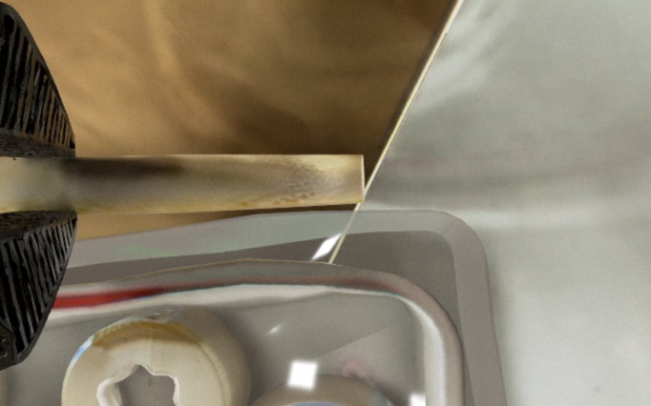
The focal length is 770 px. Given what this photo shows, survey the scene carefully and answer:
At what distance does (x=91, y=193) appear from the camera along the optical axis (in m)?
0.188

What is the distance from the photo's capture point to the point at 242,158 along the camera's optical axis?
0.187 metres

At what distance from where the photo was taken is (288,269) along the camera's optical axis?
0.209 meters

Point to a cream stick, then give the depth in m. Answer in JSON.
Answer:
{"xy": [176, 183], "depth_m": 0.185}

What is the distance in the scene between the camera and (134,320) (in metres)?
0.247

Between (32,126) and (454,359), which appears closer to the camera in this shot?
(32,126)

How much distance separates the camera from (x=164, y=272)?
217 mm

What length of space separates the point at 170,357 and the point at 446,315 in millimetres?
90

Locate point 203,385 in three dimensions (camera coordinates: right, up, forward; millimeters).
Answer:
(-38, -57, 243)

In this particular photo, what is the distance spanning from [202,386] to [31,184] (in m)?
0.089

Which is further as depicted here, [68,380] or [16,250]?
[68,380]

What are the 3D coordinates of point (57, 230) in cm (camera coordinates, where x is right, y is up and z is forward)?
(-6.1, -0.6, 17.5)

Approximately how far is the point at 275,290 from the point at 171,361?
4.8cm

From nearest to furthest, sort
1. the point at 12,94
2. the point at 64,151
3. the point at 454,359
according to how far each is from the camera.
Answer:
the point at 12,94
the point at 64,151
the point at 454,359

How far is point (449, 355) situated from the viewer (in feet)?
0.690

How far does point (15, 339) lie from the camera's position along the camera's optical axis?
15.0cm

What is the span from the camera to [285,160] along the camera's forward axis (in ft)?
0.607
